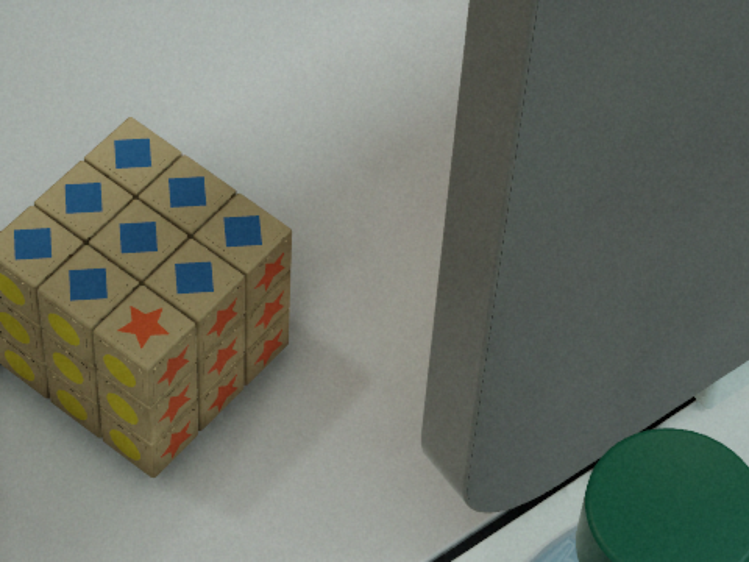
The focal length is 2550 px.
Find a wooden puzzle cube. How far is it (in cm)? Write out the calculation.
Position in the image: (200, 273)
Opposite edges: (56, 405), (224, 181)
Size in the image = √((224 - 56)² + (405 - 181)²) = 280 px
Actual size ≈ 7.7 cm
Distance from the camera = focal length × actual size / size in the image = 2550 × 7.7 / 280 = 70.1 cm
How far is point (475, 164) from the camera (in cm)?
52.3
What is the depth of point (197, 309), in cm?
63.7
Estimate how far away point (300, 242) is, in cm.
71.9
